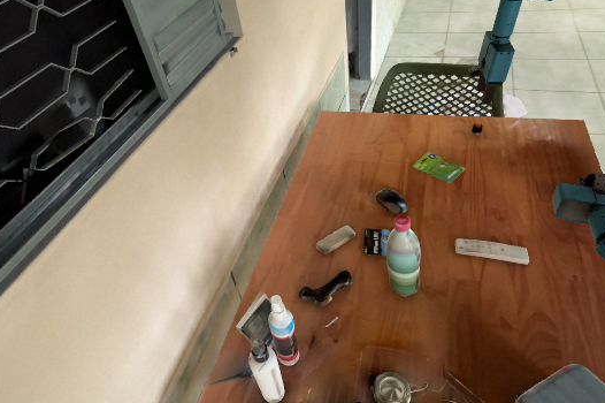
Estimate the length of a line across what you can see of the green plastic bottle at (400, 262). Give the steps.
Real span ~ 6.4 cm
Edge pixels: (386, 263), (419, 261)
Span in pixels = sqrt((419 - 386)**2 + (263 - 261)**2) = 33 px
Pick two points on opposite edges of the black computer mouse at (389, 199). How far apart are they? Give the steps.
Real span ~ 8.3 cm
Edge pixels: (380, 190), (402, 212)
Span in pixels = sqrt((402 - 380)**2 + (212 - 190)**2) = 31 px
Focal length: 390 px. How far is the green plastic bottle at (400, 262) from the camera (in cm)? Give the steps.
Depth = focal length * real span / span in pixels = 390 * 6.4 / 33 = 75.6 cm
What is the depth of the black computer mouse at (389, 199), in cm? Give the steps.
Depth = focal length * real span / span in pixels = 390 * 8.3 / 31 = 104.4 cm
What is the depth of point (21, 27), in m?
0.634
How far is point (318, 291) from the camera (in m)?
0.905
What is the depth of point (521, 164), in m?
1.097
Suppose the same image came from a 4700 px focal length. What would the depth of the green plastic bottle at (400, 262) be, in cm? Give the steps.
Depth = focal length * real span / span in pixels = 4700 * 6.4 / 33 = 911.5 cm
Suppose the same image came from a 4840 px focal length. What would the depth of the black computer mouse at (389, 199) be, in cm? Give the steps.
Depth = focal length * real span / span in pixels = 4840 * 8.3 / 31 = 1295.9 cm
